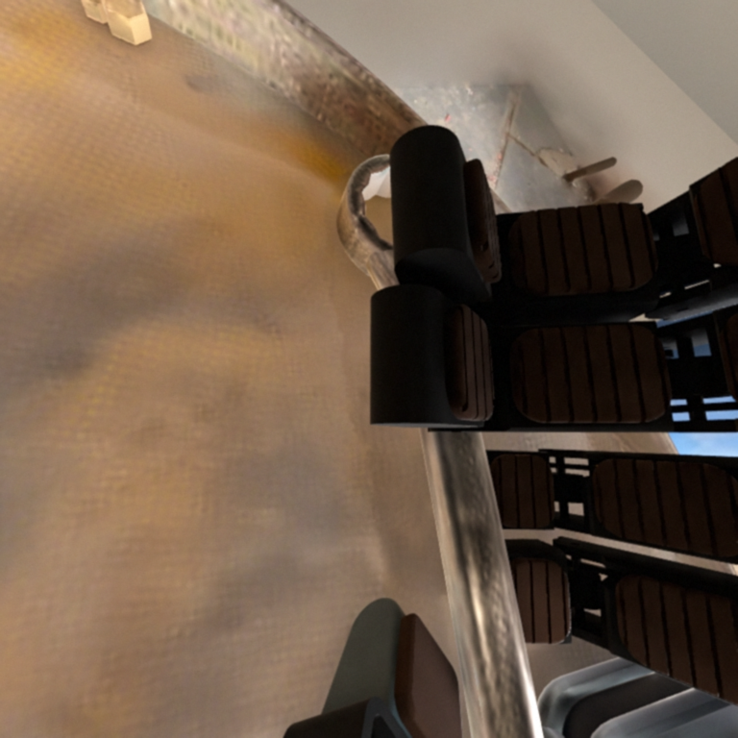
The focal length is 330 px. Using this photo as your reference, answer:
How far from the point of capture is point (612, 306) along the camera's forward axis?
0.066m

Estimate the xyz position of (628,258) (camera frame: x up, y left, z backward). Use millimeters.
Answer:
(21, -49, -63)

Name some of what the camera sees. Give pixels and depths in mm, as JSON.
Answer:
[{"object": "large ring spanner", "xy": [462, 503], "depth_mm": 73}]

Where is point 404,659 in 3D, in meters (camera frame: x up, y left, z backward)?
(-0.053, -0.006, -0.061)

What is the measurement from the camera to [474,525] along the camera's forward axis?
72 mm

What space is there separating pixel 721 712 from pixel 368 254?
0.156m

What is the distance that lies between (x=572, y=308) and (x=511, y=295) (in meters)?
0.013

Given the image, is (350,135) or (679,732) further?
(350,135)

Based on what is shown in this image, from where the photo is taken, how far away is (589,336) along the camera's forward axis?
0.199ft

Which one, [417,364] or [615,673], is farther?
[615,673]

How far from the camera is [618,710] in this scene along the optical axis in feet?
0.294

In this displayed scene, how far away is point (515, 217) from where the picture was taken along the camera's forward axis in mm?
68

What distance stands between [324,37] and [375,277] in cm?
7.6

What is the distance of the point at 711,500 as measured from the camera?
0.220ft

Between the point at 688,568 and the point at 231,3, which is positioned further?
the point at 231,3

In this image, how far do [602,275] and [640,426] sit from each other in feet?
0.092

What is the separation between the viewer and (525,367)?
6.1 centimetres

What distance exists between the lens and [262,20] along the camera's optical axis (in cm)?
10.0
